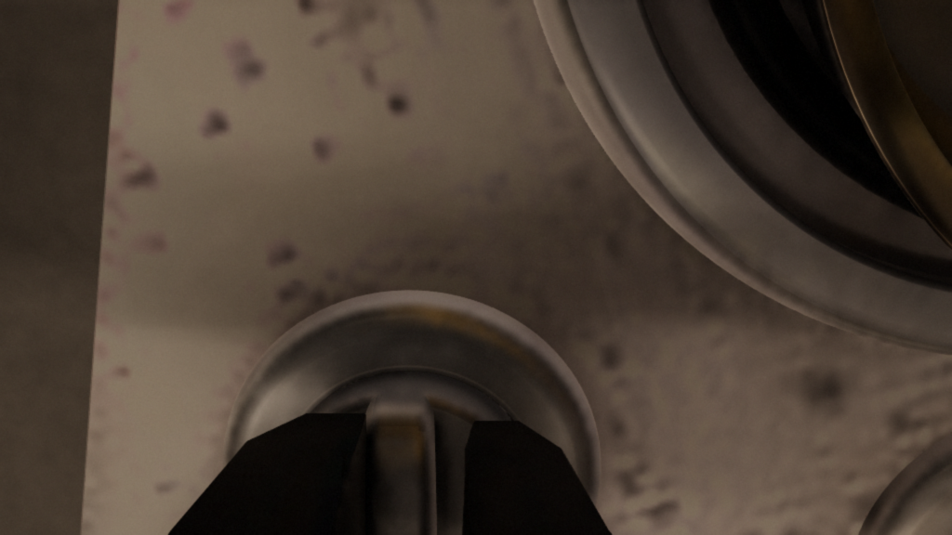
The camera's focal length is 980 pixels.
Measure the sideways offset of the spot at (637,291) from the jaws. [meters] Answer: right 0.030 m
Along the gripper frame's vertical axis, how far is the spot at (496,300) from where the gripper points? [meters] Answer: up 0.022 m
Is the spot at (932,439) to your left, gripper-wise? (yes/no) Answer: no
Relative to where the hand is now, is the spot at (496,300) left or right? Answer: right
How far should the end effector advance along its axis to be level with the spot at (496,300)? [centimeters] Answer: around 1.6 cm
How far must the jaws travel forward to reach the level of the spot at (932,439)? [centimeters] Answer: around 1.6 cm
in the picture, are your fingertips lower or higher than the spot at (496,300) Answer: lower
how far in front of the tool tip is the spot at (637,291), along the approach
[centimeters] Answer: around 1.6 cm
